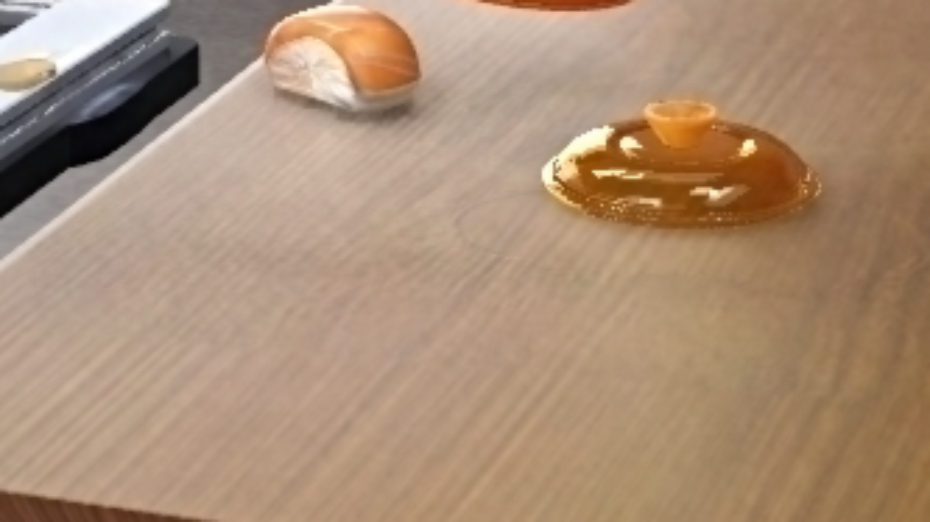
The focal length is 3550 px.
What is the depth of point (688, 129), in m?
1.12
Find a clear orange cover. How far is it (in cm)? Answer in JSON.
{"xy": [657, 171], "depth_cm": 110.8}
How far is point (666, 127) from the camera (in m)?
1.12
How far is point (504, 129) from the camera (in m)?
1.21
